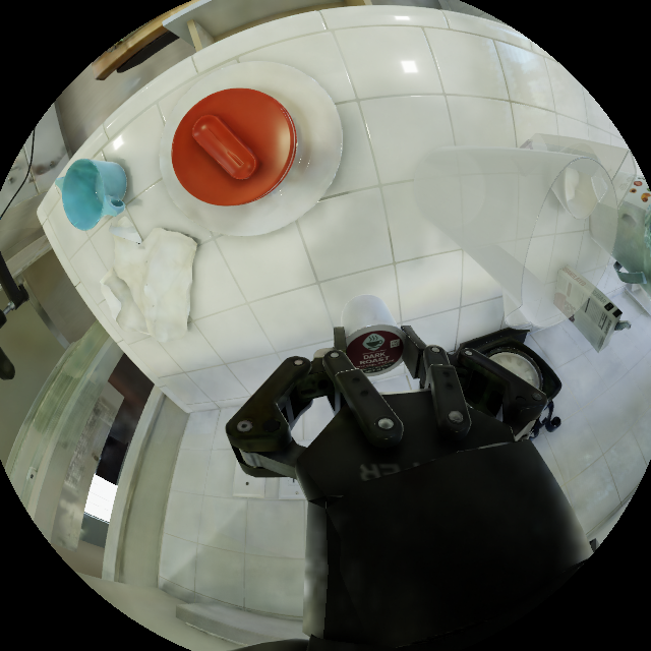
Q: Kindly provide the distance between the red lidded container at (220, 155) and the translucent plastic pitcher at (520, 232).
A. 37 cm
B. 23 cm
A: B
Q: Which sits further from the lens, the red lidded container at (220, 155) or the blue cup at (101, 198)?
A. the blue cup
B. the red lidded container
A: A
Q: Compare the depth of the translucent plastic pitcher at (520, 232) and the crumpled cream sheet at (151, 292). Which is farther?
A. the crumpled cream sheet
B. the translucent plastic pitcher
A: A
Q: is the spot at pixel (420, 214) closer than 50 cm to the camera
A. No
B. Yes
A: B
